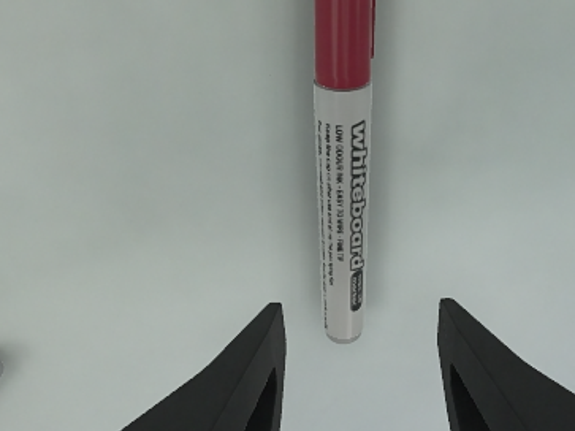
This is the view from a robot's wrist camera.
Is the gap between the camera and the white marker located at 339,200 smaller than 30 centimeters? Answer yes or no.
Yes
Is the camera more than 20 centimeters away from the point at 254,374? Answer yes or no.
No
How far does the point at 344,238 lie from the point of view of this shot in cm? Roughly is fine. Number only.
15
